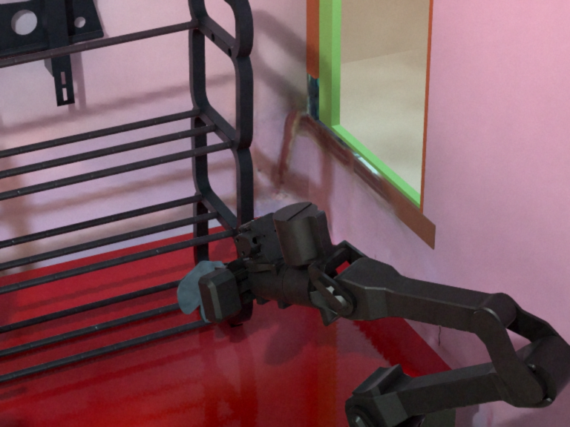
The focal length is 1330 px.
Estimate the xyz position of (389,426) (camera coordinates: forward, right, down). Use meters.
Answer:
(1.634, 0.128, 0.263)

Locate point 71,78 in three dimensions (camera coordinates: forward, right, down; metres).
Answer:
(2.020, -0.325, -0.206)

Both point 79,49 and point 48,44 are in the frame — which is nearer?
point 79,49

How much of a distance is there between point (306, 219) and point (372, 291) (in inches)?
4.74

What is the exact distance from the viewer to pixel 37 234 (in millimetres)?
1918

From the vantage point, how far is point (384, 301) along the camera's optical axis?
156.8cm

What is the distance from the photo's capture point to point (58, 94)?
2023 millimetres

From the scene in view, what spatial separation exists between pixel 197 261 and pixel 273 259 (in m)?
0.434

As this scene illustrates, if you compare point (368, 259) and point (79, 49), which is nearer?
point (368, 259)

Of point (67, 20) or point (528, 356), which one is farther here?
point (67, 20)

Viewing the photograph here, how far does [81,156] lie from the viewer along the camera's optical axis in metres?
1.826

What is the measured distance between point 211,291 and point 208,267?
0.136 meters

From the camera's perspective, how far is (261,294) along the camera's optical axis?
1.699 m

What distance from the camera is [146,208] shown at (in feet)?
6.499

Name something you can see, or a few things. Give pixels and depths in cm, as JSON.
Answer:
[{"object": "black metal rack", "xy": [202, 205], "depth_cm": 205.0}]

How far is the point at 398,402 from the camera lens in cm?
162.4

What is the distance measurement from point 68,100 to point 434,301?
0.769 m

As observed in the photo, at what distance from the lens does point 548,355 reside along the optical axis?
4.834 feet
